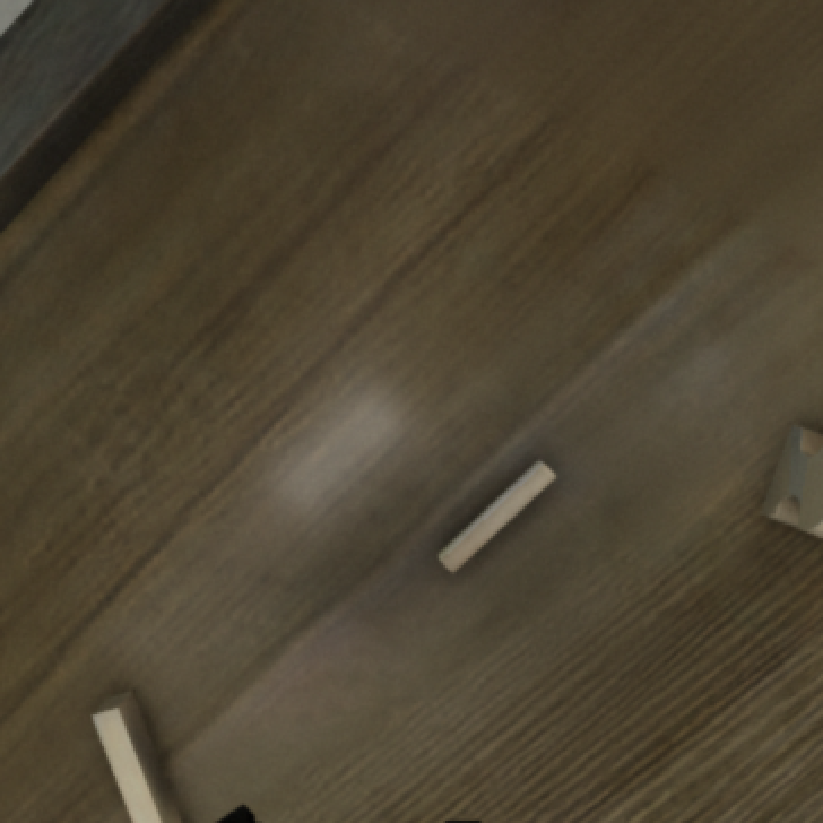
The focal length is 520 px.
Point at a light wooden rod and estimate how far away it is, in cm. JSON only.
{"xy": [451, 555], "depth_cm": 17.5}
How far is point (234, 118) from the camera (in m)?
0.17
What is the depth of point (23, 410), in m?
0.18
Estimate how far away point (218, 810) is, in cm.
19.4
